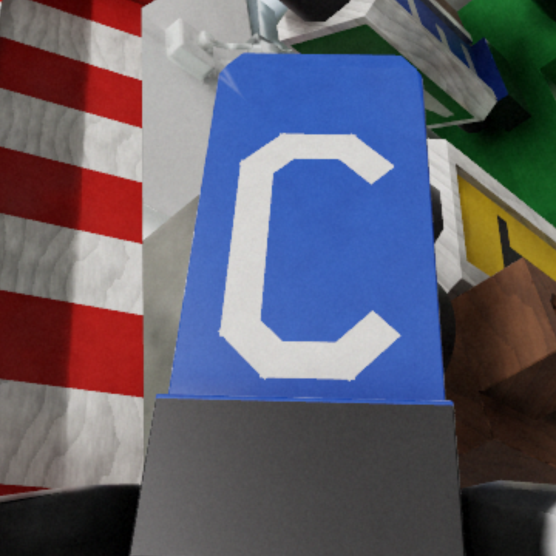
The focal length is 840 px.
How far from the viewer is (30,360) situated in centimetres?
23.8

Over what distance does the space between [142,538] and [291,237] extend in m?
0.05

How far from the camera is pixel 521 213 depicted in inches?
9.55

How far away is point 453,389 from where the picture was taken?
0.19 metres

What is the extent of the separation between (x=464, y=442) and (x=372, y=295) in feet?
0.24

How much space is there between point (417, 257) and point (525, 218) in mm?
134

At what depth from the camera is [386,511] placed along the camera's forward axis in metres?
0.10

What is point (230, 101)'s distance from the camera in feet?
0.46

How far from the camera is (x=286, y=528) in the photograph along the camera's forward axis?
3.78 inches

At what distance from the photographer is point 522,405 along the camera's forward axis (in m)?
0.19

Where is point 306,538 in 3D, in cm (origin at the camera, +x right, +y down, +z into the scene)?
(0.3, 2.8, 9.5)

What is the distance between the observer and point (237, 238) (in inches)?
4.94

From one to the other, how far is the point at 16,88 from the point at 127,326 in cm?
10.0

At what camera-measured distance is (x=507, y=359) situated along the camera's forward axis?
0.18 meters

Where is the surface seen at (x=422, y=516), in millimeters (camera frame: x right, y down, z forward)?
(16, 26, 96)

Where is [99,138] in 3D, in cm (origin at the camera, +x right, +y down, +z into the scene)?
(-6.4, -5.0, 30.0)

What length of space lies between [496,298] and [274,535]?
0.349 ft
